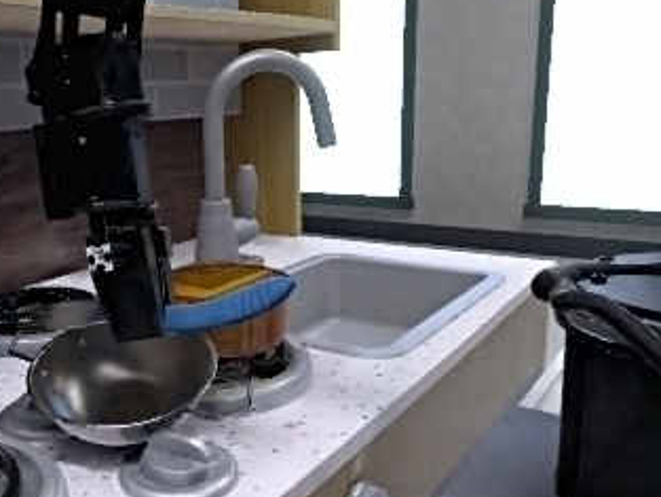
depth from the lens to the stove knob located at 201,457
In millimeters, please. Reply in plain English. I'd say 298 millimeters.
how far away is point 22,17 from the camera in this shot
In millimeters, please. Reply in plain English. It's about 460 millimeters away.
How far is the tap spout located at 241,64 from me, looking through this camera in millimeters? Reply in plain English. Around 623 millimeters.
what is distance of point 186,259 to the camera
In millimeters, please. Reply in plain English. 731 millimeters, roughly.
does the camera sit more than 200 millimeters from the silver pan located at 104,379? Yes
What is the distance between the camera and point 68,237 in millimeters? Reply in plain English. Roughly 656 millimeters from the viewpoint.
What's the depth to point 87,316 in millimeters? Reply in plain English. Around 312 millimeters.
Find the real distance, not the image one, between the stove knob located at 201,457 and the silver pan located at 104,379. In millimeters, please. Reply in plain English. The distance is about 99 millimeters.
